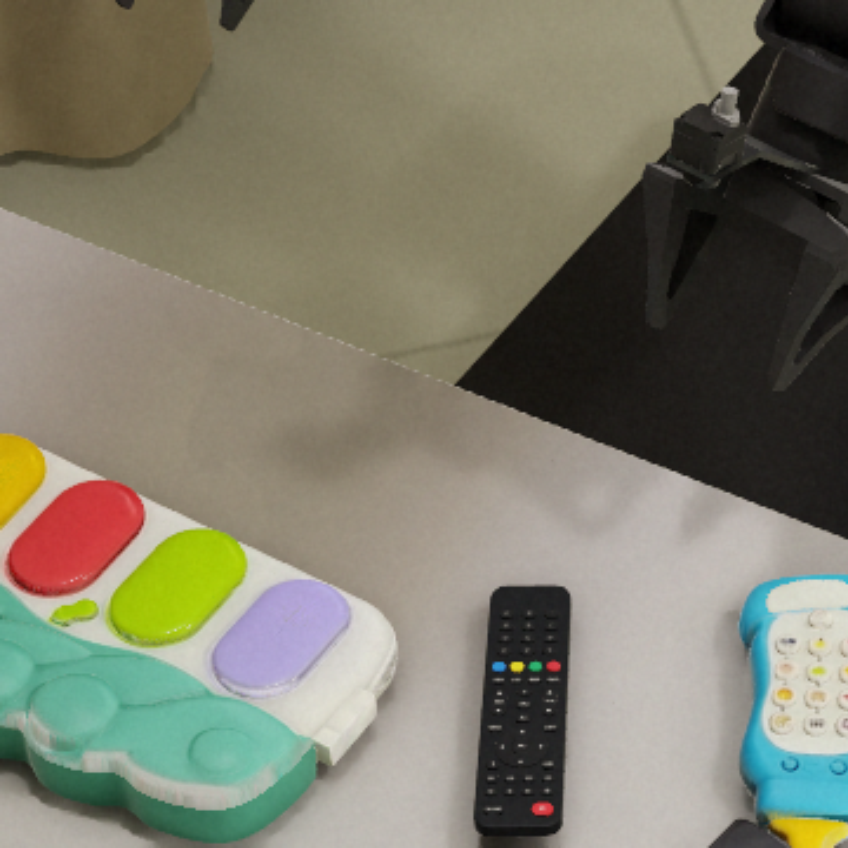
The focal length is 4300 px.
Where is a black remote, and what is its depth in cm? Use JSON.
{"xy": [517, 672], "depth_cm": 203.4}
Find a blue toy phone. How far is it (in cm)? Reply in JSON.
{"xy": [799, 679], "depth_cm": 201.2}
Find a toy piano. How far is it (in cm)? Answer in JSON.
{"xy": [248, 700], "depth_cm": 201.4}
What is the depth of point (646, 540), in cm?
211.9
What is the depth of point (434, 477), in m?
2.152
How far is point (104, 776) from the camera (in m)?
1.988
